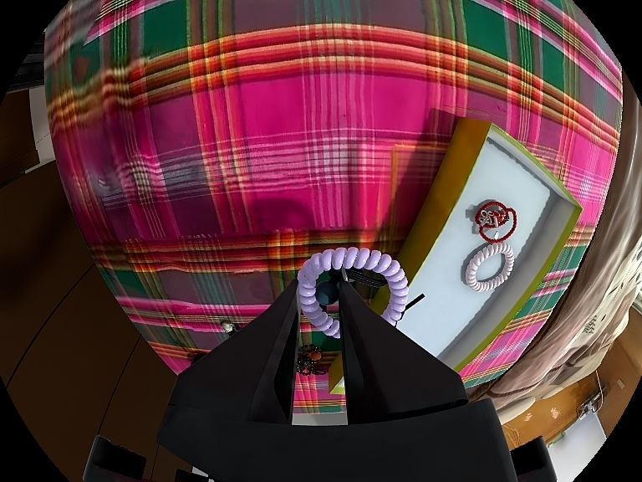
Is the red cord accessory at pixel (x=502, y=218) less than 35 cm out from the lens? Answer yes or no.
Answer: yes
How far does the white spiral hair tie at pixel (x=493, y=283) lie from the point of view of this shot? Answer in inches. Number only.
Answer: 7
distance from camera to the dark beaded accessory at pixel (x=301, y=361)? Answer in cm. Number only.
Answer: 23
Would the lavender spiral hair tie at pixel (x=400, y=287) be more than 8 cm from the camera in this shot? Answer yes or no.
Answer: yes
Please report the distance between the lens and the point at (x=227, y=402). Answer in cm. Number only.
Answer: 4
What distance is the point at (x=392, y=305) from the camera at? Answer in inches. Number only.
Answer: 4
